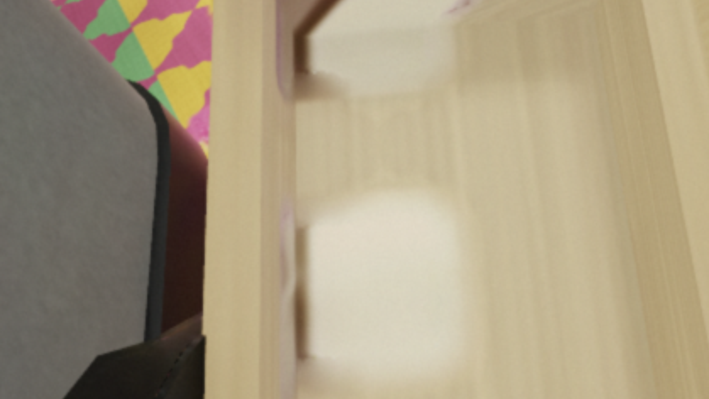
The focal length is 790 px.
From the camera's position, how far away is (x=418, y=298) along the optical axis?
139 millimetres

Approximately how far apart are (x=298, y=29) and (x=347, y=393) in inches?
2.76

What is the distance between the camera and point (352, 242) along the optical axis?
5.67 inches

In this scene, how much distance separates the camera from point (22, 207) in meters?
0.284

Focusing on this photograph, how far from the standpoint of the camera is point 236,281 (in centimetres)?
11.1

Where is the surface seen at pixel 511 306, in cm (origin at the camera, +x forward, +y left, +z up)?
(13.7, -2.7, -1.9)

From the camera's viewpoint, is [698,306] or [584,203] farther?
[584,203]

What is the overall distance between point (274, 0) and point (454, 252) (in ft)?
0.180

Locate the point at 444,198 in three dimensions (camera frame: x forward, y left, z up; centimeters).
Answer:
(14.5, -1.7, 0.0)

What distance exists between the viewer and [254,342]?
10.8cm

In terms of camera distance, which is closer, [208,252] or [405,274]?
[208,252]

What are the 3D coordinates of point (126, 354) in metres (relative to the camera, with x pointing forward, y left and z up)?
(0.104, 0.029, -0.020)

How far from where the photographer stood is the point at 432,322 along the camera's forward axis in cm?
13.8

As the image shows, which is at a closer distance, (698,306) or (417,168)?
(698,306)

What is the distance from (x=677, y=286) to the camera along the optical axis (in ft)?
0.373

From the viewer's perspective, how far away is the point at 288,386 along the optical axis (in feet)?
0.422

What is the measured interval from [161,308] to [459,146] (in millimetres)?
215

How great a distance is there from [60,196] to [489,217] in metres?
0.214

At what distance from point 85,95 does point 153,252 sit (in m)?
0.077

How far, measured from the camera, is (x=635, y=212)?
13.4cm

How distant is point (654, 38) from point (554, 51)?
0.121 ft
